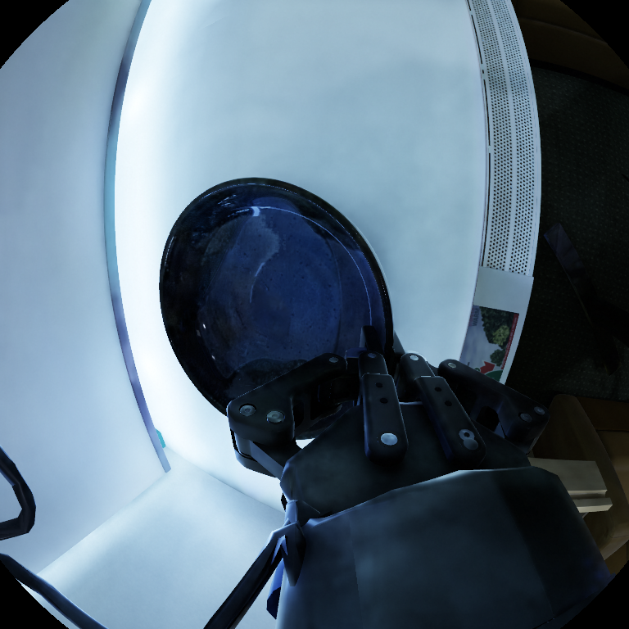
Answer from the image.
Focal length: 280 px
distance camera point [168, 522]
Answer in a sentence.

Point [168, 522] is at a depth of 305 mm.

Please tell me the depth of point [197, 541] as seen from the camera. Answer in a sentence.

Point [197, 541] is at a depth of 286 mm.

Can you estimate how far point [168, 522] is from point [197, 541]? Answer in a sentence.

The real-world distance between point [197, 541] and point [168, 522] is approximately 62 mm.

